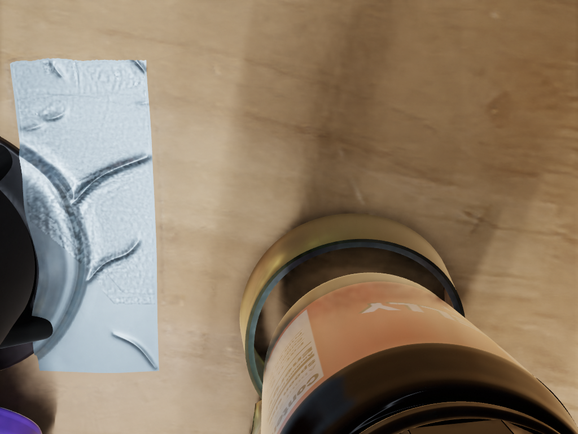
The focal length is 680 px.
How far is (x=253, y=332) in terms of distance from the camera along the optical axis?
248 millimetres

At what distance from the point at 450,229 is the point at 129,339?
136 millimetres

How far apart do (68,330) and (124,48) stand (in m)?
0.114

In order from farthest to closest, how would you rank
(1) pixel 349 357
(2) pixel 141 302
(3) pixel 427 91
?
(2) pixel 141 302 > (3) pixel 427 91 > (1) pixel 349 357

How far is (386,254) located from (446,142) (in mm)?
49

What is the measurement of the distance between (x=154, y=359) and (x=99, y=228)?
5.9 centimetres

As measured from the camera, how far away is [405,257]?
271 mm

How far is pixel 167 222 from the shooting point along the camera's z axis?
0.264 m

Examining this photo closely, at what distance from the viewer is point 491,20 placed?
24.6cm

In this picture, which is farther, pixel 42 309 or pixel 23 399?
pixel 23 399

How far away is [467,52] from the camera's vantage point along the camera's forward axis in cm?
24.9

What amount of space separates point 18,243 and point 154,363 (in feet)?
0.248

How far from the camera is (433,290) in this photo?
27.5 centimetres

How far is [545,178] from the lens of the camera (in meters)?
0.263

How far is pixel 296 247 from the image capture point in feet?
0.810

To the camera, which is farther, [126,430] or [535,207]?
[126,430]

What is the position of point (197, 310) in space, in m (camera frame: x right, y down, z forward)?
(-0.037, 0.038, 0.275)

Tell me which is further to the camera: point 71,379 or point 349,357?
point 71,379

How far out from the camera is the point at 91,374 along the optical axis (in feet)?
0.924

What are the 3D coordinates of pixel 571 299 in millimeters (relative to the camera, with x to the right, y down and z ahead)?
(115, 34, 279)

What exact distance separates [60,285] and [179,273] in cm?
4.6

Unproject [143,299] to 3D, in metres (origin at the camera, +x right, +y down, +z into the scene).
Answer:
(-0.058, 0.033, 0.272)

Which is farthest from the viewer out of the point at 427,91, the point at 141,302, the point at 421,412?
the point at 141,302
